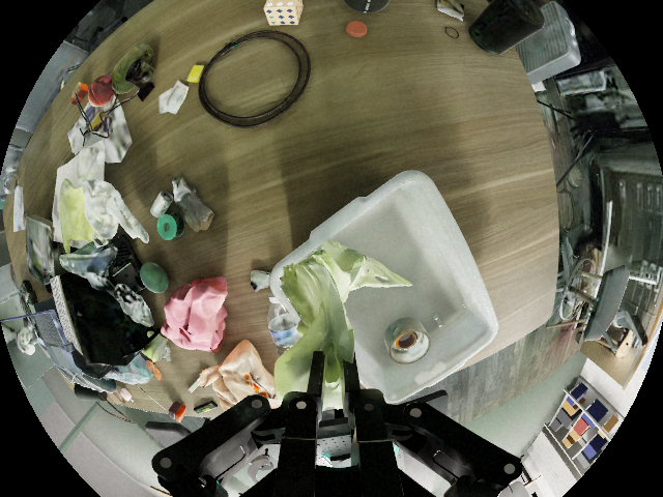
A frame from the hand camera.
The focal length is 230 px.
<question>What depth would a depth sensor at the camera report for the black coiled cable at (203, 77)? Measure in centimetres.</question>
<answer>30.8</answer>
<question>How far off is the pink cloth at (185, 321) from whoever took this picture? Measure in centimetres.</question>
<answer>32.3</answer>
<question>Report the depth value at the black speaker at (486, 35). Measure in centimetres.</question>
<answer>25.3</answer>
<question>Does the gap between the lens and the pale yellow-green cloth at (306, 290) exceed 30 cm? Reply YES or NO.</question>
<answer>NO.</answer>
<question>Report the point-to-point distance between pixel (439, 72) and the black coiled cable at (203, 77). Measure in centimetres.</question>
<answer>44.6</answer>
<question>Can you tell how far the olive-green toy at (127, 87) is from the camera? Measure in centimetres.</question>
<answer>28.5</answer>
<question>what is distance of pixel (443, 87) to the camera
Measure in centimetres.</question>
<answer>33.1</answer>
